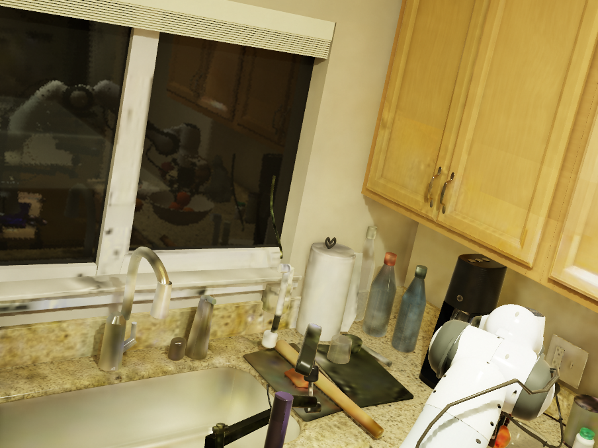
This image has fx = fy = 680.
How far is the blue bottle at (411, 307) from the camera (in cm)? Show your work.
True size ≈ 30.3 cm
Edges: (401, 352), (422, 265)
Size in the image = √((422 − 401)² + (352 − 265)²) = 89 px
Depth = focal length × true size / size in the image = 680 × 30.3 / 89 = 231.5 cm
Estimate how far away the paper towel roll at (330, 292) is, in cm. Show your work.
True size ≈ 32.6 cm
Edges: (322, 341), (340, 243)
Size in the image = √((340 − 322)² + (341 − 243)²) = 100 px
Depth = focal length × true size / size in the image = 680 × 32.6 / 100 = 221.7 cm
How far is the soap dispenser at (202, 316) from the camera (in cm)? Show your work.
True size ≈ 19.5 cm
Edges: (194, 359), (207, 294)
Size in the image = √((207 − 194)² + (359 − 294)²) = 66 px
Depth = focal length × true size / size in the image = 680 × 19.5 / 66 = 200.9 cm
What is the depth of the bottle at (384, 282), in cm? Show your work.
True size ≈ 30.3 cm
Edges: (372, 336), (391, 252)
Size in the image = √((391 − 372)² + (336 − 252)²) = 86 px
Depth = focal length × true size / size in the image = 680 × 30.3 / 86 = 239.6 cm
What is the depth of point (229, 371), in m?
2.02
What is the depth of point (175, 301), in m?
2.02
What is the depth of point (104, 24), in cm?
172.9
